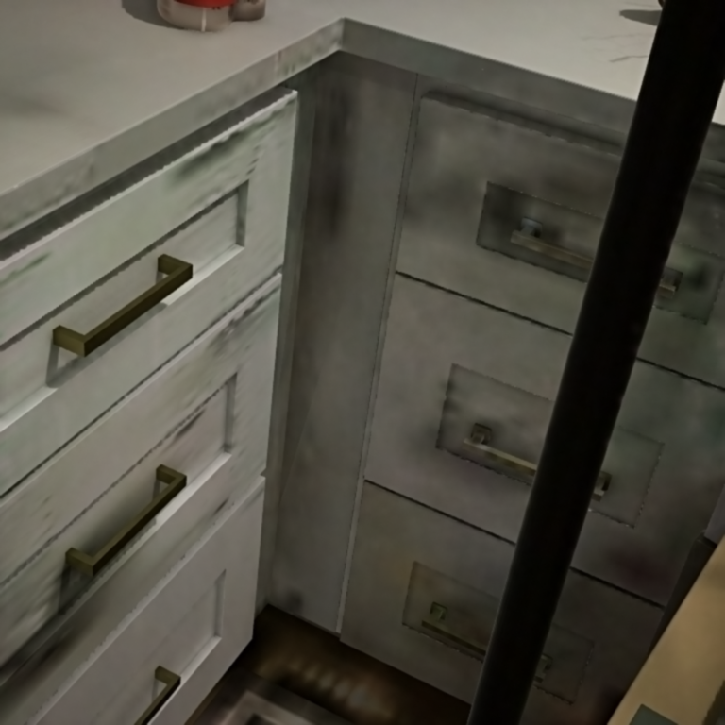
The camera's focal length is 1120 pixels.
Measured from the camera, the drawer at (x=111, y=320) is 0.82 meters away.
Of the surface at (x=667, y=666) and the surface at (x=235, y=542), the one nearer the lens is the surface at (x=667, y=666).
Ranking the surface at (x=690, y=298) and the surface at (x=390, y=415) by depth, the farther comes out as the surface at (x=390, y=415).
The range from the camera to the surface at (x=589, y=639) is 1.23 meters.
